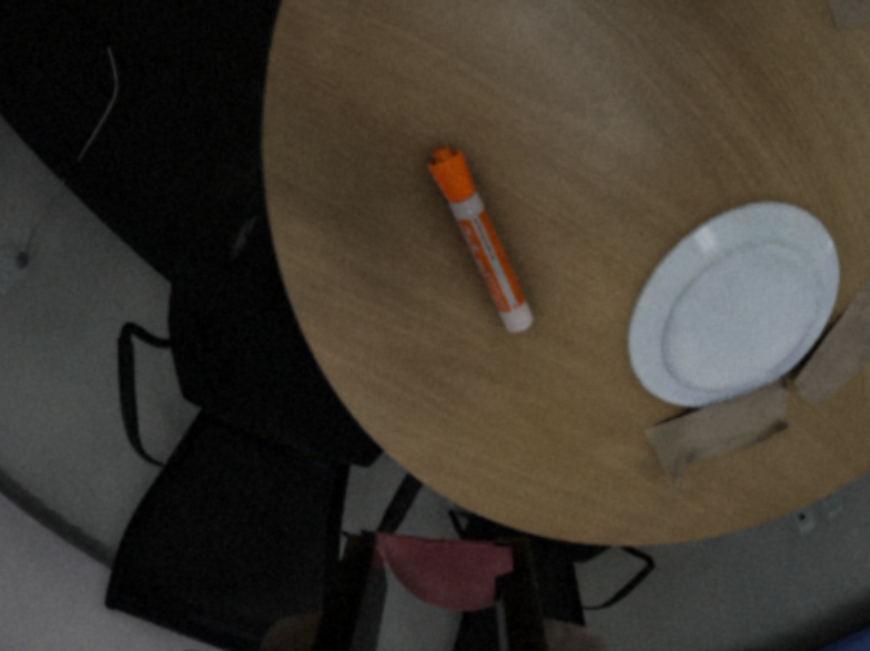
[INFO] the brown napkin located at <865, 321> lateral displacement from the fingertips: 36.5cm right
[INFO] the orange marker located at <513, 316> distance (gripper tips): 17.5cm
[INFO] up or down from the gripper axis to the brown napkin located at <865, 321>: up
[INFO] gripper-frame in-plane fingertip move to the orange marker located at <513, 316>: 3.7cm right / 2.2cm up
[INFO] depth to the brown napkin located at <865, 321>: 25.5cm
